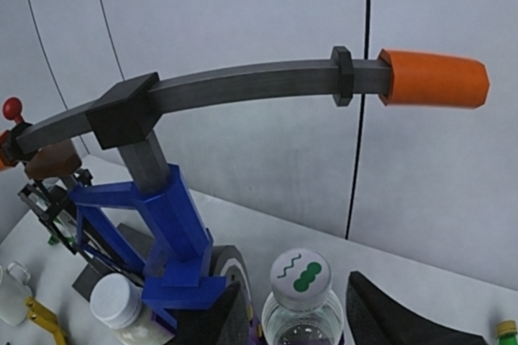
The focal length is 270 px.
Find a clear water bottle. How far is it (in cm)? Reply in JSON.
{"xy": [309, 310], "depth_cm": 13.0}
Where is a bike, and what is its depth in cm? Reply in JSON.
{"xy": [197, 277], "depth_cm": 14.3}
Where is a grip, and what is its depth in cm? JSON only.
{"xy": [419, 89], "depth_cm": 9.3}
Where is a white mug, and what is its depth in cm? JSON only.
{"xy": [1, 290], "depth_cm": 25.7}
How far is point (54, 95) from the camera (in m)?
0.497
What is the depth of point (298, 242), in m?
0.414
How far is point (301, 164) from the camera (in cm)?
34.6
